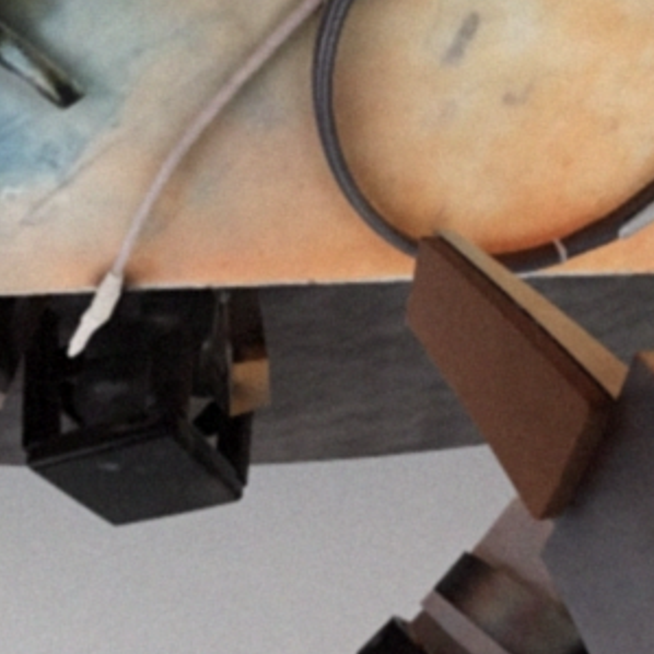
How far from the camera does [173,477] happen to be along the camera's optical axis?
3.180 ft

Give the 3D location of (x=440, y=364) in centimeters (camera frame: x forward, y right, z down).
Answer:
(8.0, 1.7, 0.5)

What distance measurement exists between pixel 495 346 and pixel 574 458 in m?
0.018

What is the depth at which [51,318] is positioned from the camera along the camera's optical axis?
3.625ft

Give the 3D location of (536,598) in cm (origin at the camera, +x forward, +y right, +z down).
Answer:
(14.6, 6.6, 7.8)

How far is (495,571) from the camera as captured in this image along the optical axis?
160 millimetres

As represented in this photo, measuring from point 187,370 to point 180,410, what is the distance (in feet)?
0.281

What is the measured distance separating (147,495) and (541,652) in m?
0.990

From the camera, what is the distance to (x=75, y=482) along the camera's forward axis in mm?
938

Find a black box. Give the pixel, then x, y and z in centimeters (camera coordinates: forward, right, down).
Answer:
[119,480], at (95.0, -37.1, 28.8)

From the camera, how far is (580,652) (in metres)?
0.134

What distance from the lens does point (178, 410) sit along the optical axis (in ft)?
2.898

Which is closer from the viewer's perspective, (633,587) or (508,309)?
(633,587)

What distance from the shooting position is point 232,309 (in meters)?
1.053

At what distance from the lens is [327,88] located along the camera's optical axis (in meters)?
0.145

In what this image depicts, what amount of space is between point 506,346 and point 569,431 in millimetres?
15
